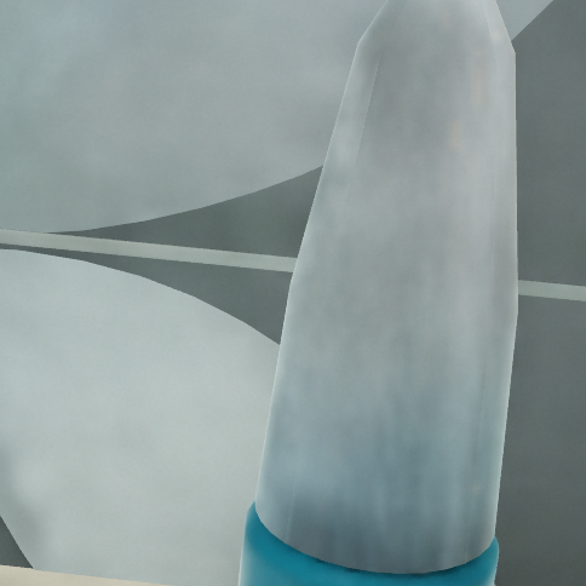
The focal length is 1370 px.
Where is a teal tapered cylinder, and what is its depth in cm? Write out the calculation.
Position in the image: (328, 541)
Edge pixels: (258, 477), (496, 522)
Apparent size = √((496 - 258)² + (522 - 477)²) = 242 px
Actual size ≈ 2.4 cm
Depth = focal length · actual size / apparent size = 1370 · 2.4 / 242 = 13.6 cm
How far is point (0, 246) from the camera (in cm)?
22.0
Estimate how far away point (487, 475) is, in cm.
13.3
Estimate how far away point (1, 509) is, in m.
0.24
